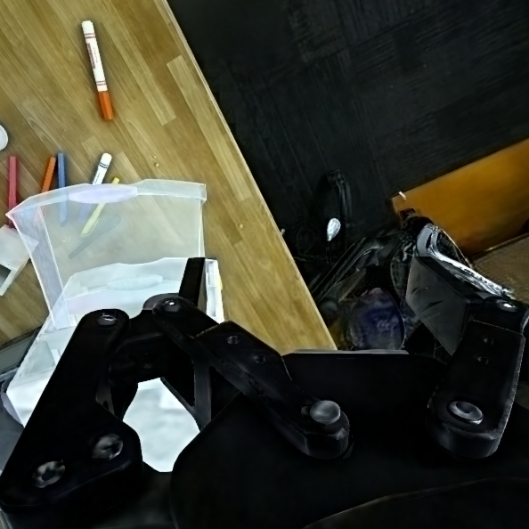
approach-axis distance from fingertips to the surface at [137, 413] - 21 centimetres.
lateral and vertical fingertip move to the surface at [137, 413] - Left by 15 centimetres, then down by 32 centimetres.
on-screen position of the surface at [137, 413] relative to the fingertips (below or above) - Below.
